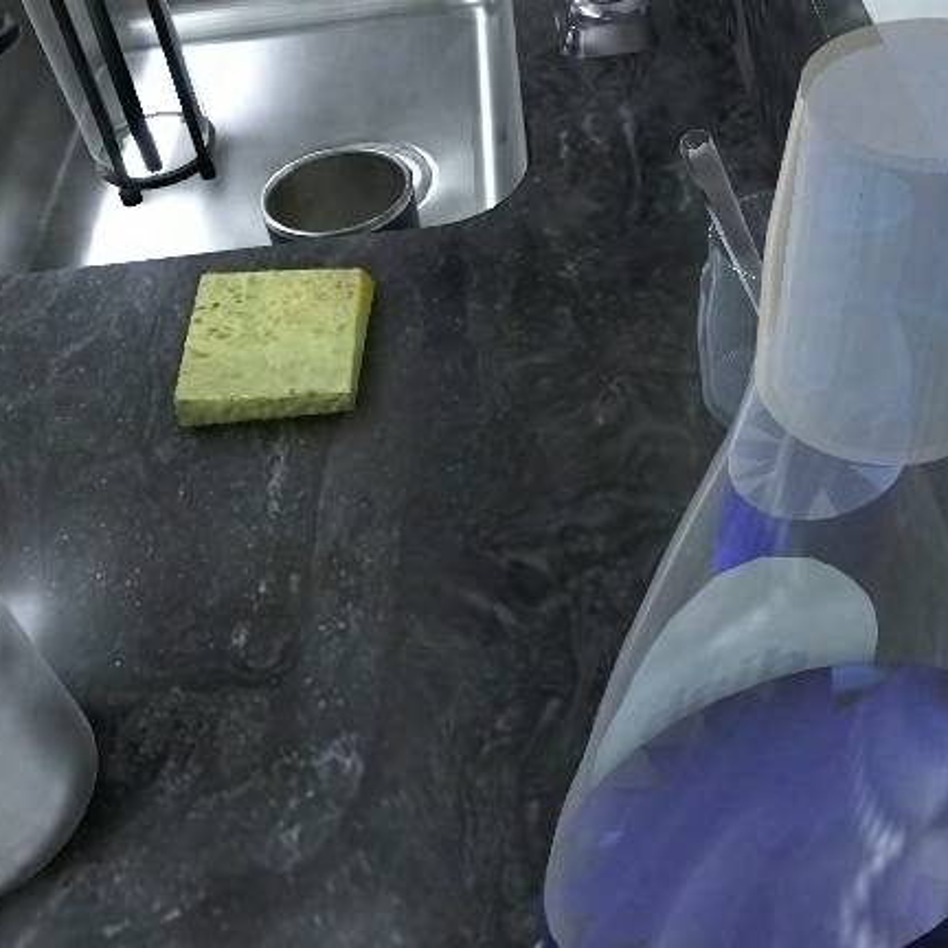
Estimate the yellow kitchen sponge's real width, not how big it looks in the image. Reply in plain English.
The yellow kitchen sponge has a width of 7.6 cm.
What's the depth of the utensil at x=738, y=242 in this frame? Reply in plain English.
The utensil at x=738, y=242 appears at a camera distance of 36.7 cm.
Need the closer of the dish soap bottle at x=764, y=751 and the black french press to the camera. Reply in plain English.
Comparing the dish soap bottle at x=764, y=751 with the black french press, the nearer to the camera is the dish soap bottle.
